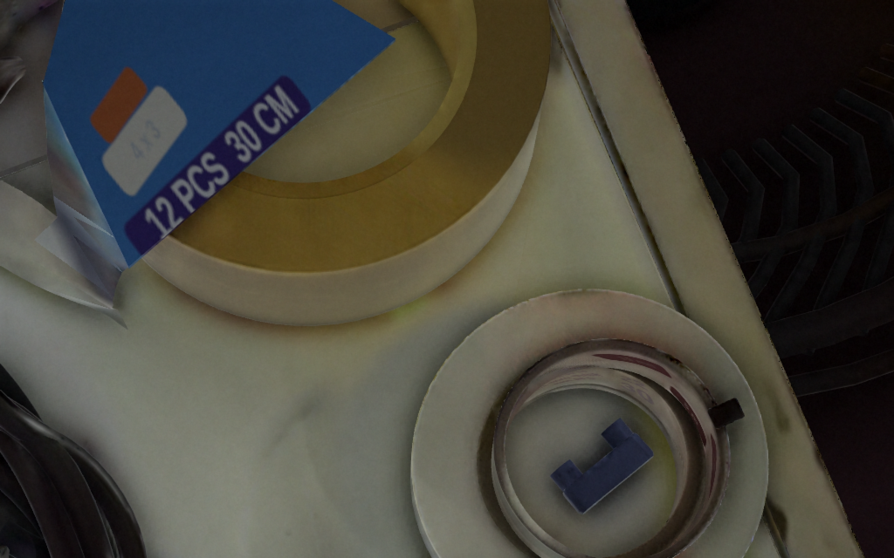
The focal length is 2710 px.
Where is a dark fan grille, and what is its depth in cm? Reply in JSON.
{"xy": [789, 332], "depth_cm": 73.5}
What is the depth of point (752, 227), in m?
0.76
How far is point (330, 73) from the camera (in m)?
0.48
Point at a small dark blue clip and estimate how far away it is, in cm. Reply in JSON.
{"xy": [618, 466], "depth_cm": 51.2}
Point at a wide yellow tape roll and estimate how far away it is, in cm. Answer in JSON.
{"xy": [458, 181], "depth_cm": 48.1}
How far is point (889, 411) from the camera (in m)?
0.79
